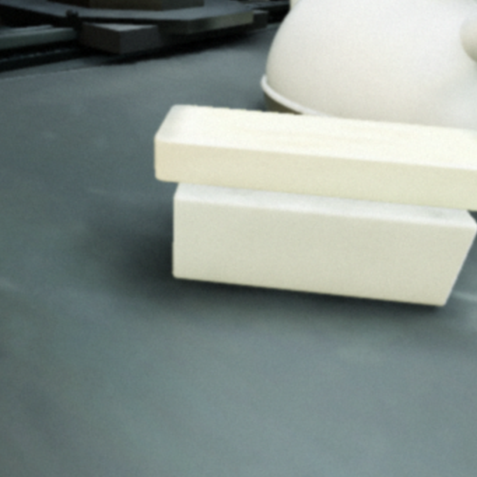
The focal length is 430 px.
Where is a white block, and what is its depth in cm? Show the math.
Location: (316, 249)
Edges: (173, 231), (464, 259)
Size in the image = √((464 - 173)² + (259 - 231)²) = 292 px
True size ≈ 6.4 cm
Distance = focal length · true size / size in the image = 430 · 6.4 / 292 = 9.4 cm
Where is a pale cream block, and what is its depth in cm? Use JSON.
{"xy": [329, 147], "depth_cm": 9.5}
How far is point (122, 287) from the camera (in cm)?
10.3
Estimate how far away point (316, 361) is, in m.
0.09
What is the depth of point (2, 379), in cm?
8.0
